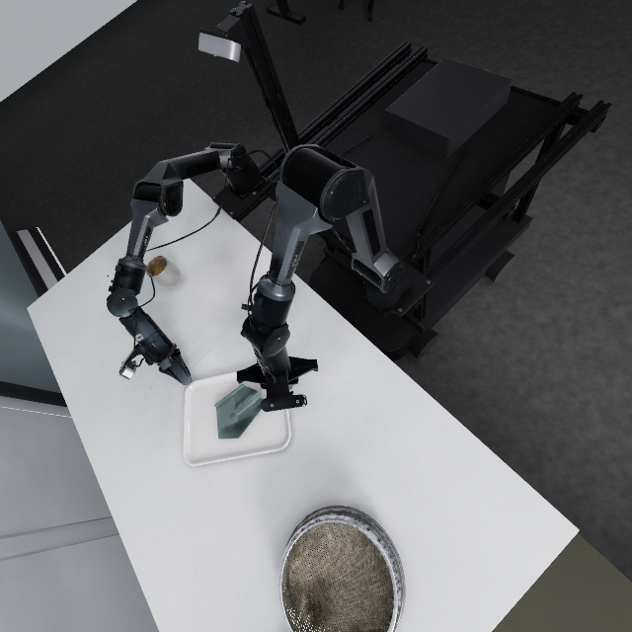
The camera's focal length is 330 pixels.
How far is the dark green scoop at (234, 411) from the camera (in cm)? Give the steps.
Real size ≈ 12.3 cm
Edge pixels: (218, 433), (252, 389)
Size in pixels = √((252 - 218)² + (433 - 389)²) = 56 px
Depth = focal length · real size / size in pixels = 330 · 12.3 / 56 = 72.5 cm
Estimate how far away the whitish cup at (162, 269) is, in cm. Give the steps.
Real size ≈ 9.5 cm
Edge pixels: (152, 259), (176, 284)
Size in pixels = √((176 - 152)² + (284 - 259)²) = 35 px
Depth = focal length · real size / size in pixels = 330 · 9.5 / 35 = 89.6 cm
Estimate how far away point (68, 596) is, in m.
0.991
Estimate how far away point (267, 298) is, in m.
0.486
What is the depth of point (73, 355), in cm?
98.1
